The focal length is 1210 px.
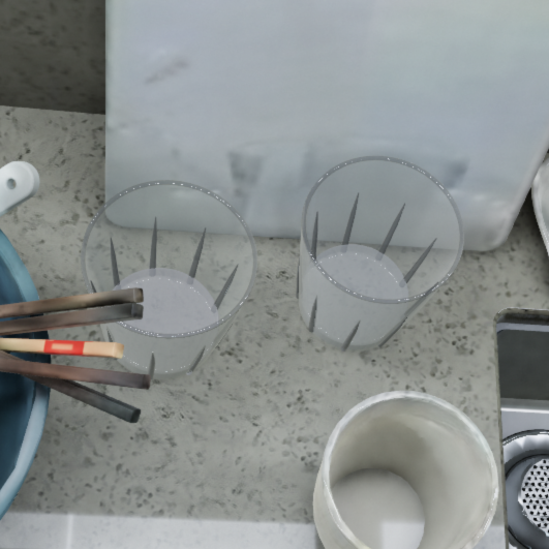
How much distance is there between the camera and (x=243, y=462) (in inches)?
27.31

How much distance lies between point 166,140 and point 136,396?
0.485 feet

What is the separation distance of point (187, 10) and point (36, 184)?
113mm

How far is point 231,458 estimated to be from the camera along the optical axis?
69.4 cm

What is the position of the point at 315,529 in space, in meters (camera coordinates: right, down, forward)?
(0.023, 0.145, 0.682)

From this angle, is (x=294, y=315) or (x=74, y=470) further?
(x=294, y=315)

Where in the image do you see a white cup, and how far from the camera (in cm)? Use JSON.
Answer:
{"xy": [393, 482], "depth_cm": 69.4}

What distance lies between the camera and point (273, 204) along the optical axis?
72.8cm

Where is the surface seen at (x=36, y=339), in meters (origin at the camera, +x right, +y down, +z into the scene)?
(-0.113, 0.031, 0.583)

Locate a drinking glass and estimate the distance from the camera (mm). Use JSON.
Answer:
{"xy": [380, 280], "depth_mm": 742}

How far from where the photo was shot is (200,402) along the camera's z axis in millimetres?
706

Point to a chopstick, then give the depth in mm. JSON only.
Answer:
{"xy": [3, 367], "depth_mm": 579}

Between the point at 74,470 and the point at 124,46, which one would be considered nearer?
the point at 124,46

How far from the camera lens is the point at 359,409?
0.614 metres

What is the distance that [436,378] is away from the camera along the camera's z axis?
0.731 meters

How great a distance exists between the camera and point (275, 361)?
722 millimetres

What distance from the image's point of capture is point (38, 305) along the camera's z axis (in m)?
0.587

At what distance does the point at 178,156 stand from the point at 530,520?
1.189ft

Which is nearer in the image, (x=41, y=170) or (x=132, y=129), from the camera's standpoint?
(x=132, y=129)

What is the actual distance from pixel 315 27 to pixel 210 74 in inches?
2.50
